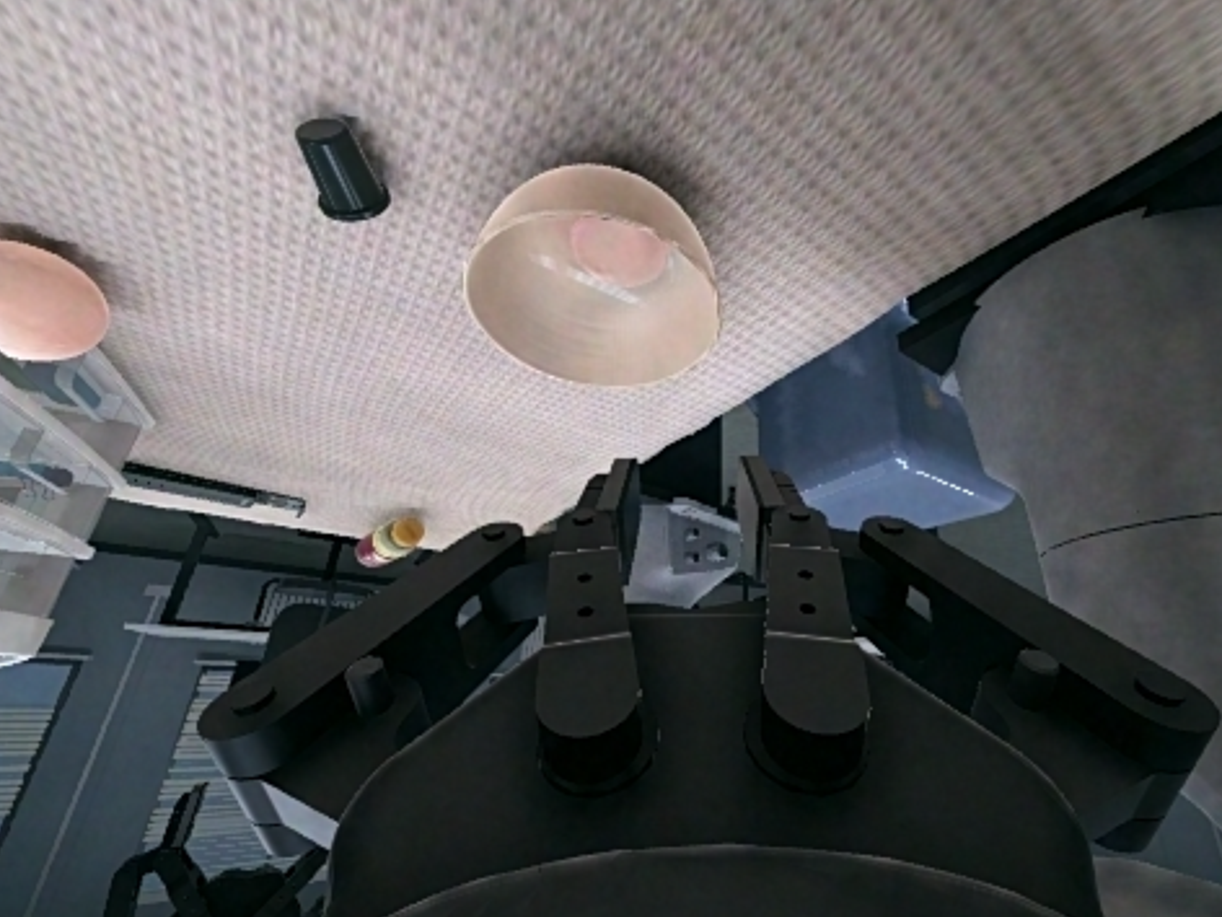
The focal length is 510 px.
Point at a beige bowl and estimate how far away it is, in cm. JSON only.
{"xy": [666, 317], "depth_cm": 27.9}
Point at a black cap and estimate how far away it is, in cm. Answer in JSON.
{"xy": [343, 177], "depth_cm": 21.0}
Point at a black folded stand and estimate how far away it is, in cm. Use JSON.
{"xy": [198, 488], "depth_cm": 60.7}
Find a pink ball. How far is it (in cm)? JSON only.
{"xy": [27, 319], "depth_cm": 26.1}
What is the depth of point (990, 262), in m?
0.275
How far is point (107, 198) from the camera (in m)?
0.250
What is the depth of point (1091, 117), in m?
0.201
